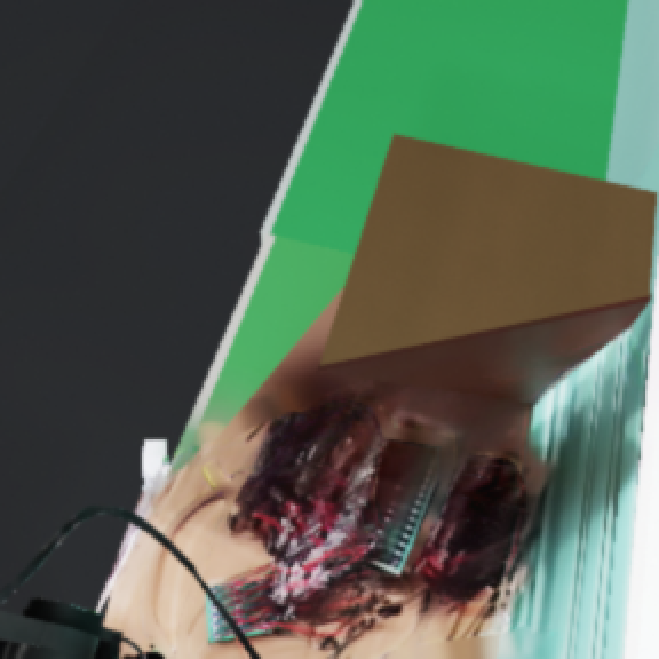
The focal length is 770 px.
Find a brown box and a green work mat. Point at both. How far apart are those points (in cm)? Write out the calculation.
Brown box: pixel (463, 298), depth ~ 67.1 cm
Green work mat: pixel (289, 296), depth ~ 92.0 cm
Offset in the image plane ~ 17.3 cm
Depth offset = 92.0 - 67.1 = 24.9 cm
Total distance = sqrt(offset in the image plane**2 + depth offset**2) = sqrt(17.3**2 + 24.9**2) = 30.3 cm
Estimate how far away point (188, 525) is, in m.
0.776
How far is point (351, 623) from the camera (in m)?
0.730
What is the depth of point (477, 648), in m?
0.730
